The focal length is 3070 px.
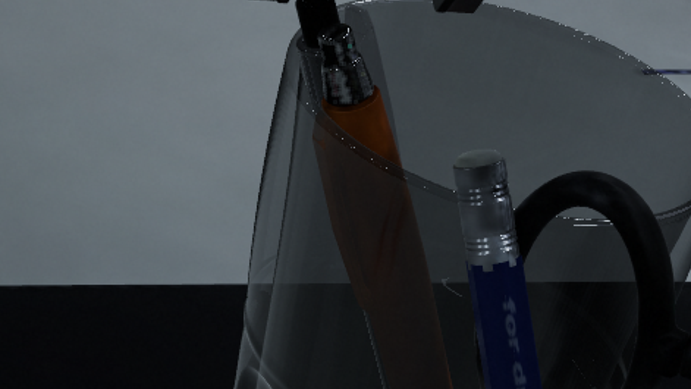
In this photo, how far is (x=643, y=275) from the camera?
1.366ft

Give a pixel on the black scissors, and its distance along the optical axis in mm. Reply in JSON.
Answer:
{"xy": [638, 235], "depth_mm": 416}

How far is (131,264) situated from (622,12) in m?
0.204

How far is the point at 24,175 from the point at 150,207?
0.031 metres

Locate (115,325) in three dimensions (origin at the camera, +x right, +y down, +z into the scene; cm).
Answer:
(-5.0, 2.8, 66.4)

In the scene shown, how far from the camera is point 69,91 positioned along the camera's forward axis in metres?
0.752

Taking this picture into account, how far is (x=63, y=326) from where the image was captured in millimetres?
661

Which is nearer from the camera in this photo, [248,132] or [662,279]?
[662,279]

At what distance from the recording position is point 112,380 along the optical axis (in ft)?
2.118

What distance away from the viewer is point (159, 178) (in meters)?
0.724

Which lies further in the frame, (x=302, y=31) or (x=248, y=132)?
(x=248, y=132)

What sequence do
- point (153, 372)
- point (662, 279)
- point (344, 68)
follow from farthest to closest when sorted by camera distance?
point (153, 372) → point (344, 68) → point (662, 279)

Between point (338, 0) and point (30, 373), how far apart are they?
0.676ft

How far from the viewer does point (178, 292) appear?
67.9 centimetres

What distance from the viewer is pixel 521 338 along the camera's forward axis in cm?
42.0

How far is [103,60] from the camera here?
0.768 meters

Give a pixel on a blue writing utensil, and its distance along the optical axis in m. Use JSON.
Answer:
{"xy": [481, 169], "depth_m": 0.415}

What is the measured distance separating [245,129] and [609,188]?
339 mm

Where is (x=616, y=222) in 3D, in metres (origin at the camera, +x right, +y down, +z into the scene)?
(0.037, 0.004, 0.416)
